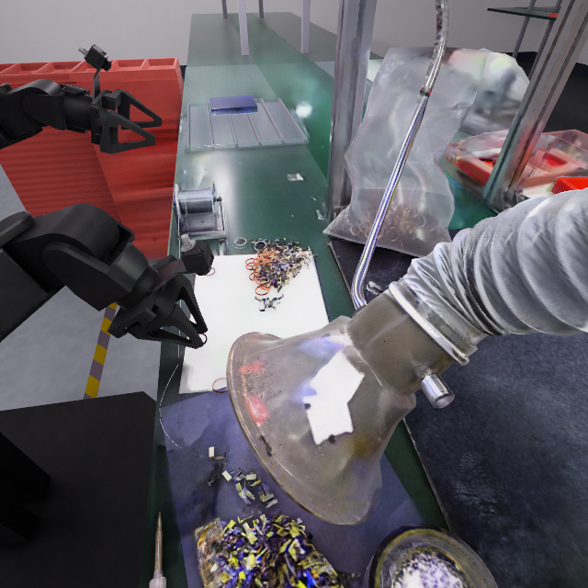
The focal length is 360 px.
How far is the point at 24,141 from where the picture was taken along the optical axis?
5.116 ft

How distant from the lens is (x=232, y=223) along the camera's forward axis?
2.503 ft

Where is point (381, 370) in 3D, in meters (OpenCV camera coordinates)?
(0.069, 0.061, 0.286)

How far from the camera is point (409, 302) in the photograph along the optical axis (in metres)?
0.28

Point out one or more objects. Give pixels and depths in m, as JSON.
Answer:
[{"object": "clear parts tray", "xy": [209, 130], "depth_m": 1.141}, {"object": "fume hood funnel", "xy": [324, 412], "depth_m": 0.282}, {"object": "thin flexible hose", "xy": [365, 260], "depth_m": 0.442}, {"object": "metal reel", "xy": [191, 204], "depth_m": 0.690}]

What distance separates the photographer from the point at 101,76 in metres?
1.46

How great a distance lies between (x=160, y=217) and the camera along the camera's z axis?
190.5cm

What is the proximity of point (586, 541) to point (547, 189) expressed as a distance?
0.78 metres

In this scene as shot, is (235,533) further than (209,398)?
No

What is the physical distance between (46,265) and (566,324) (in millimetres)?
437

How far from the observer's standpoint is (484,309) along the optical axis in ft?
0.79

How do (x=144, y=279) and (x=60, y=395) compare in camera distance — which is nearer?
(x=144, y=279)

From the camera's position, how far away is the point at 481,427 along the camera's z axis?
0.42m

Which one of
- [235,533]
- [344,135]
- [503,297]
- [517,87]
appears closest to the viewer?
[503,297]

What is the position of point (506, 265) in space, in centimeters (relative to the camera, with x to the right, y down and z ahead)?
(12.9, -1.7, 22.0)

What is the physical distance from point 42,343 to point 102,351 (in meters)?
0.29

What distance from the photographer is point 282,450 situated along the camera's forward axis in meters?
0.28

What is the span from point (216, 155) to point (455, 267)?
36.70 inches
